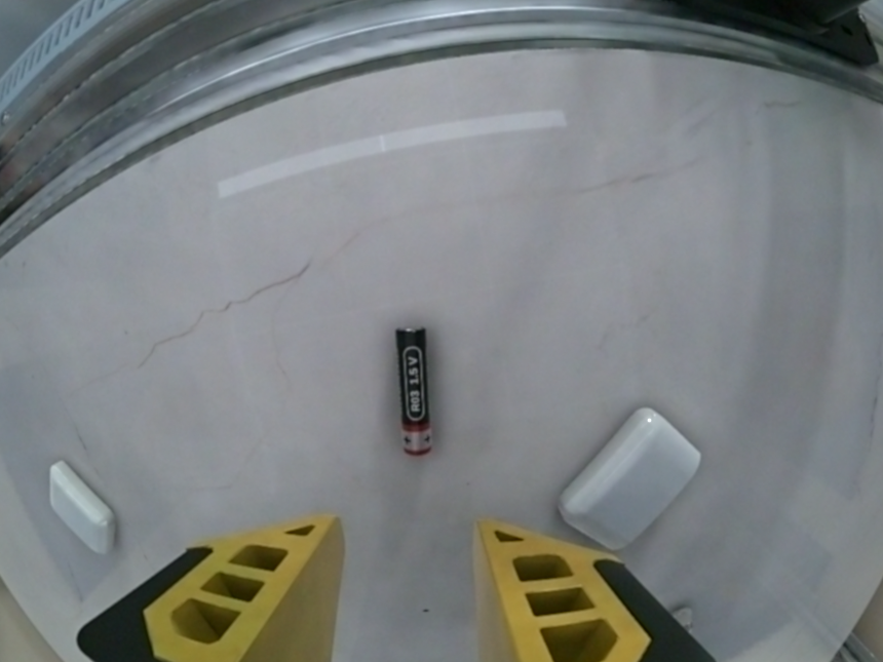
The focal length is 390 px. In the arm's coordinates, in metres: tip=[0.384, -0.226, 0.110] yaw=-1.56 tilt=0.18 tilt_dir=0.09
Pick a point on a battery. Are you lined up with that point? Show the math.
Battery: at (412, 343)
Going straight down, the gripper lands at: (420, 452)
Offset right in the picture ≈ -0.002 m
Offset up in the picture ≈ 0.043 m
Picture right, in the arm's axes = (cos(yaw), sin(yaw)) = (cos(-1.56), sin(-1.56)) = (0.011, -1.000)
Picture up, in the arm's axes = (-sin(yaw), cos(yaw)) = (1.000, 0.011)
Move = offset right · picture right + offset up · picture up = -0.002 · (0.011, -1.000) + 0.043 · (1.000, 0.011) = (0.043, 0.002) m
Target = tip + move = (0.384, -0.226) + (0.043, 0.002) = (0.427, -0.224) m
Length of the move = √(0.043² + 0.002²) = 0.043 m
Lined up (within 0.02 m)? 0.043 ≥ 0.02, so no
